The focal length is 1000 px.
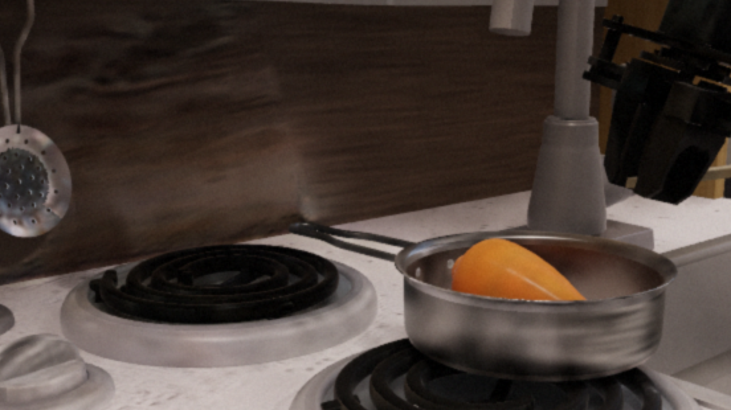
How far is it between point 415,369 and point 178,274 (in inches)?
6.17

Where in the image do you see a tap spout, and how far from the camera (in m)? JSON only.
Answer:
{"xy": [518, 3], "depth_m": 0.443}

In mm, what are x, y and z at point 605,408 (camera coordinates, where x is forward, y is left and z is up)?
(294, -72, -61)

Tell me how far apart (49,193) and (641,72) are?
0.278 m

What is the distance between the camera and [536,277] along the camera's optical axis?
0.333m

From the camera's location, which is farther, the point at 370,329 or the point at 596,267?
the point at 370,329

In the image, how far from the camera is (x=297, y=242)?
56.9 cm

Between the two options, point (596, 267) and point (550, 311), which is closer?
point (550, 311)

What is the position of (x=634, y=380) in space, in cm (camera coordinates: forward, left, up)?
(31.8, -8.7, -5.7)

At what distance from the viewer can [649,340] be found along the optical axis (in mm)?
318

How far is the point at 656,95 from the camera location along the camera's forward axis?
396mm

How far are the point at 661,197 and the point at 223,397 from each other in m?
0.188

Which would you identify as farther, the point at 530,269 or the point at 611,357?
the point at 530,269

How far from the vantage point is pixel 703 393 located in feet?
1.131

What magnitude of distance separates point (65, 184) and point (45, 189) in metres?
0.010

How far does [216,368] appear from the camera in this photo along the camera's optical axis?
37.9cm

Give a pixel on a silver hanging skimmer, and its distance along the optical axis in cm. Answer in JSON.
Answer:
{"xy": [11, 131], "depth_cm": 46.7}

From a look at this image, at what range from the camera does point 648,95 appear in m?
0.394

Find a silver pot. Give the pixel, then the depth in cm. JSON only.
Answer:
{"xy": [497, 332], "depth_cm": 30.5}

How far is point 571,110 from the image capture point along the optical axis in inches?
20.45
